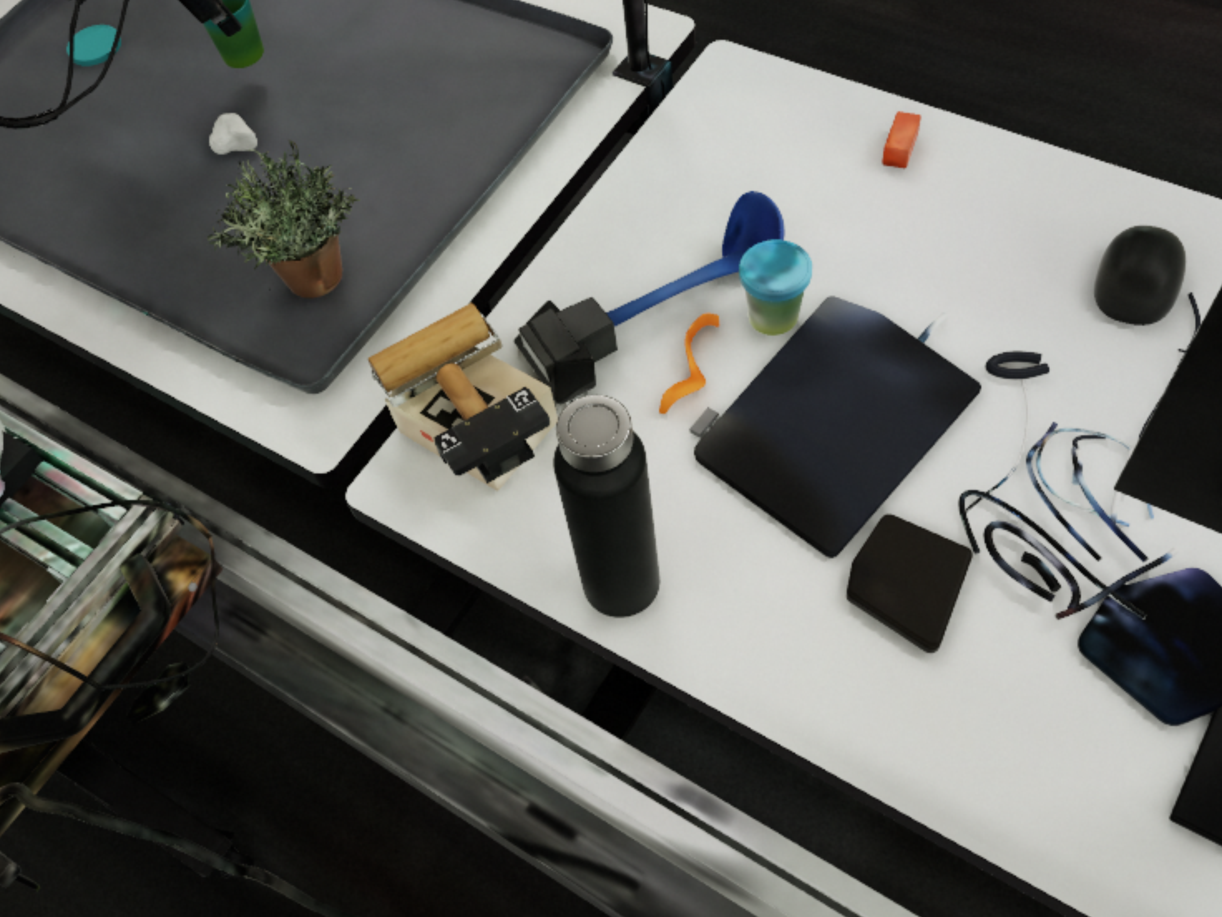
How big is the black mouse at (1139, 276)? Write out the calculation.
Real size ≈ 10.5 cm
Endpoints: (1125, 321), (1157, 226)
Apparent size = √((1157 − 1125)² + (321 − 226)²) = 100 px
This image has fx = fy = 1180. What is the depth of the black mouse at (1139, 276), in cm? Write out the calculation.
Distance = focal length × real size ÷ apparent size = 1180 × 10.5 ÷ 100 = 123.9 cm
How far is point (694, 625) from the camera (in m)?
1.080
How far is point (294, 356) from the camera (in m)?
1.281
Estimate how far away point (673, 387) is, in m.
1.185
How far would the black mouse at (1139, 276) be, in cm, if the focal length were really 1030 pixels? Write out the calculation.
Distance = focal length × real size ÷ apparent size = 1030 × 10.5 ÷ 100 = 108.2 cm
